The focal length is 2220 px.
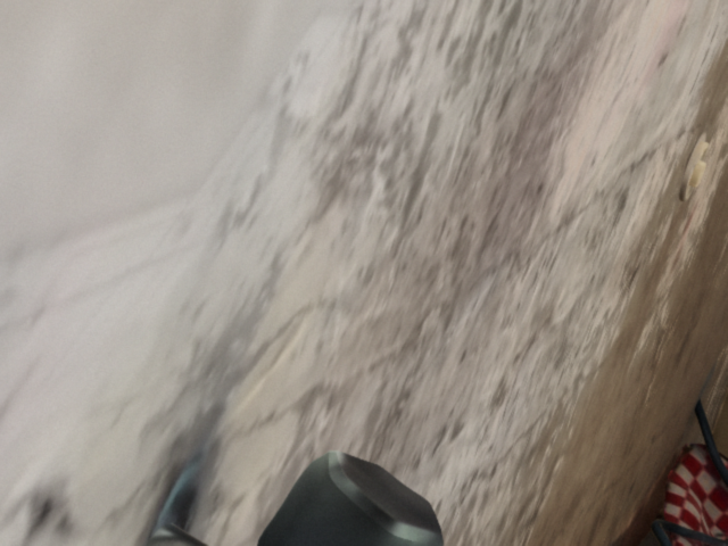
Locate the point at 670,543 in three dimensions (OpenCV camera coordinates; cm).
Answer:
(16.2, 14.3, 117.3)

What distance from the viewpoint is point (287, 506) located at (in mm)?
462

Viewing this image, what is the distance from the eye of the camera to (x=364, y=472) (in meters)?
0.458

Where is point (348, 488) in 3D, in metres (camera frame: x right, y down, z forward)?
(-0.003, 0.043, 0.448)

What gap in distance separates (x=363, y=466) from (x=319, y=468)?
0.034ft

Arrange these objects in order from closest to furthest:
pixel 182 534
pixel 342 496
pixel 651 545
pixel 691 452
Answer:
1. pixel 342 496
2. pixel 182 534
3. pixel 651 545
4. pixel 691 452

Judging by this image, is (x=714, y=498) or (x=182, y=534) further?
(x=714, y=498)

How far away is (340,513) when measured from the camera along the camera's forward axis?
17.68 inches

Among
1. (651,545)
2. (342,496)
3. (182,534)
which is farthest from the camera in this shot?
(651,545)

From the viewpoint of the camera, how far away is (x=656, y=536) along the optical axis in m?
1.179

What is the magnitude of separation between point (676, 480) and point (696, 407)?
0.223ft

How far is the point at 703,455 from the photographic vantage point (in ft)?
4.338

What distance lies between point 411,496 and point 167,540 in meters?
0.056

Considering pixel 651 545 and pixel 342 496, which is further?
pixel 651 545

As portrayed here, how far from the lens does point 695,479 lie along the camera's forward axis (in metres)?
1.305

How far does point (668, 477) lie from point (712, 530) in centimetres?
4.2

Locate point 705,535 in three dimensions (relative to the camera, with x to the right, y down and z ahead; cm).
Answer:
(19.0, 14.5, 123.4)

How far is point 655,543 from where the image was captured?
124.1 centimetres

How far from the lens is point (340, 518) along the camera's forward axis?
1.474ft

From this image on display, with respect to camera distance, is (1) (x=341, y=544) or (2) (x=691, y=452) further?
(2) (x=691, y=452)

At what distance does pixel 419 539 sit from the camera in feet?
1.477

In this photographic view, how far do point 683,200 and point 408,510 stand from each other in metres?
0.546
